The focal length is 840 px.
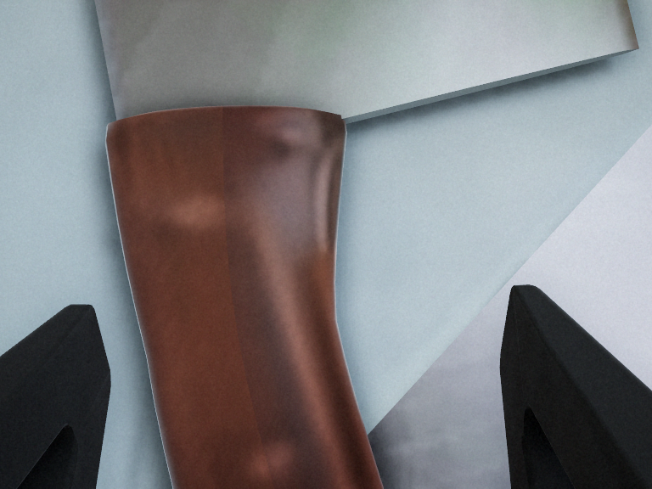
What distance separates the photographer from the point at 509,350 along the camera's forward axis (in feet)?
0.334

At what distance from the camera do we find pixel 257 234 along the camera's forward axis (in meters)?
0.136

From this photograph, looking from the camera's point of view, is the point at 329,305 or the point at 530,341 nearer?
the point at 530,341

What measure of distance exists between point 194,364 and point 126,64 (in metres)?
0.055

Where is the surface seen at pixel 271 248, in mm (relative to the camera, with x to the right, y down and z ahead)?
(-9, 1, 136)

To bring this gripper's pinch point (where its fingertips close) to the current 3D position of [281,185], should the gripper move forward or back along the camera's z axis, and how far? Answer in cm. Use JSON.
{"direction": "forward", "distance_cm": 3.2}

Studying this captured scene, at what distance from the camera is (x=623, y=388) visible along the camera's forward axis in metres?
0.074

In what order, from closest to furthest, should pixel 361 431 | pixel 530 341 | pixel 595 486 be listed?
pixel 595 486 → pixel 530 341 → pixel 361 431

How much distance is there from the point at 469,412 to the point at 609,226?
0.043m

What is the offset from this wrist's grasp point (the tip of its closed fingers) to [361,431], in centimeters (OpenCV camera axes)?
(0.9, 1.9, 2.7)

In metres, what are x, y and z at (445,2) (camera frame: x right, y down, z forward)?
(0.022, -0.044, 0.152)

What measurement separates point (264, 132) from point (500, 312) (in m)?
0.052

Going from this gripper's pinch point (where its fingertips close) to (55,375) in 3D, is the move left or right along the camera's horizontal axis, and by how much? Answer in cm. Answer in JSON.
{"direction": "left", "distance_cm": 2.6}

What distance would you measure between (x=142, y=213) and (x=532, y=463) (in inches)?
3.02

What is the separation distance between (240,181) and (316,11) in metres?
0.036

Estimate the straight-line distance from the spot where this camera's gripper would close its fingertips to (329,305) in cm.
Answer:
3.1

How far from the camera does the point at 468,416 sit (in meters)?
0.146

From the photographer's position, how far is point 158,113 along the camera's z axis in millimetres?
144

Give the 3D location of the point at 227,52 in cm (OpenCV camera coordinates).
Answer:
(-1.7, -3.4, 15.0)

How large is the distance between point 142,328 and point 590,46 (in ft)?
0.306

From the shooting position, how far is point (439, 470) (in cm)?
14.4

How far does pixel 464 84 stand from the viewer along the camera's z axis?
14.9cm

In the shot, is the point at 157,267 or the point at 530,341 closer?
the point at 530,341

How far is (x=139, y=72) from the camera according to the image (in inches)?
5.86

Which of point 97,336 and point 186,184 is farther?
point 186,184

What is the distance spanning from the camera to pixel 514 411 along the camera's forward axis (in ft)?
0.325

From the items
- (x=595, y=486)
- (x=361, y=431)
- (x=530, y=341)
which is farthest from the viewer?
(x=361, y=431)
